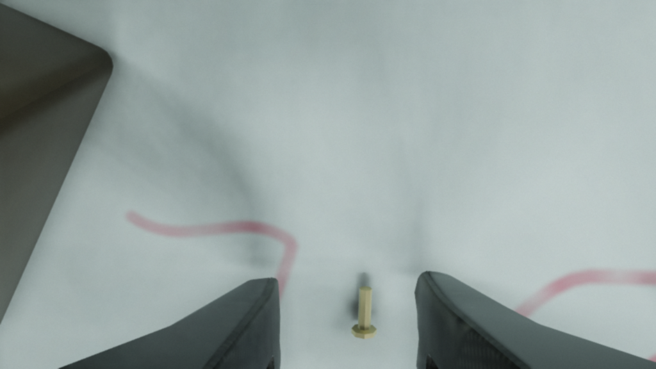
Report the depth value at the small metal fastener at pixel <366, 300>. Report lengths in millimetres.
116 mm

What depth would a depth sensor at the camera report for the spot at <107, 97> in millimetres?
107 mm

is the spot at <113, 259> closer than 90 mm to the camera
no

what depth is the spot at <445, 216> at
Report lengths in millimetres.
113 mm

